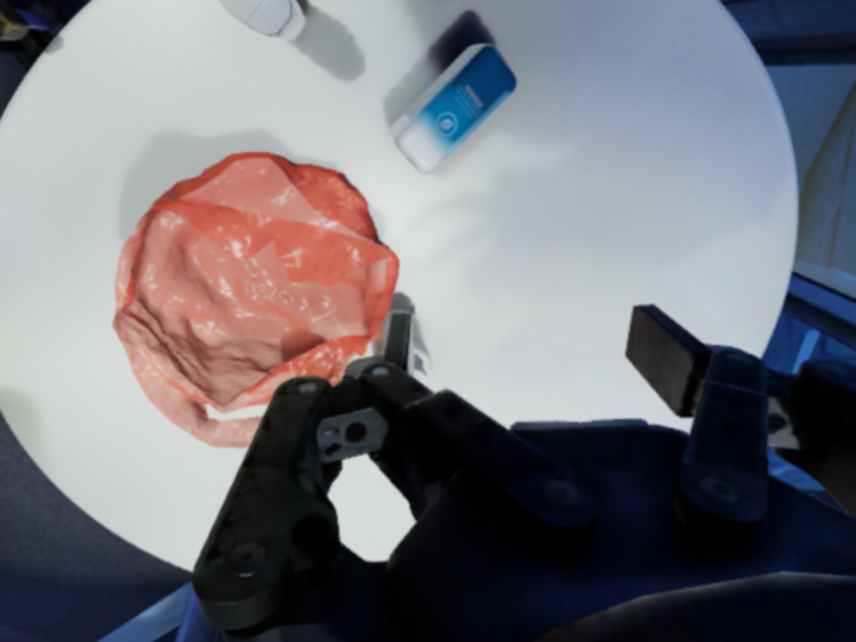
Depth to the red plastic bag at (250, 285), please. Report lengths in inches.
16.6 in.

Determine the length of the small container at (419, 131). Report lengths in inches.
3.8 in.

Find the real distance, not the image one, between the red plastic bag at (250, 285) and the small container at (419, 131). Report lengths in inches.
8.6 in.

